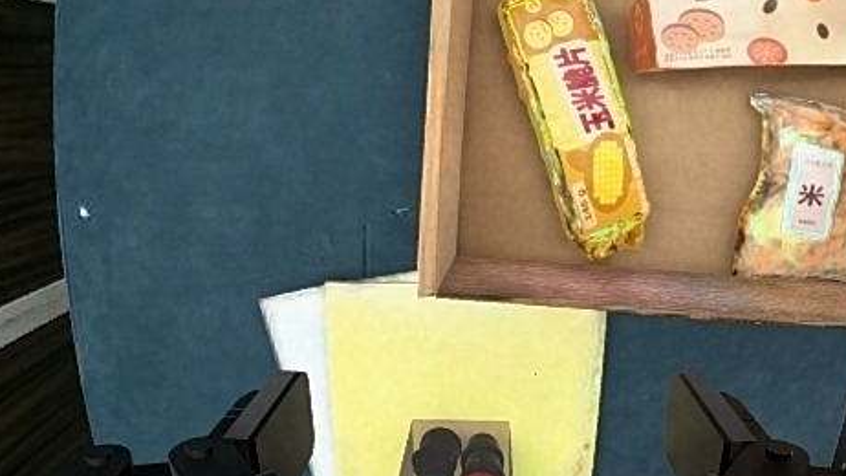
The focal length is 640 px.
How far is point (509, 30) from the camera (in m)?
0.388
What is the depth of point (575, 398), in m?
0.500
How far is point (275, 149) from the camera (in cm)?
45.7
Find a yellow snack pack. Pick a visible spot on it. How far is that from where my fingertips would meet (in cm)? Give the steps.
Where the fingertips would meet: at (489, 401), depth ~ 15.3 cm
Yellow snack pack: at (568, 57), depth ~ 38.9 cm
Ahead = object depth - fingertip depth = 38.9 - 15.3 = 23.6 cm
Right of the fingertips ~ 5.2 cm
Down from the fingertips ~ -17.4 cm
Straight-line distance = sqrt(ahead**2 + right**2 + down**2) = sqrt(23.6**2 + 5.2**2 + (-17.4)**2) = 29.8 cm
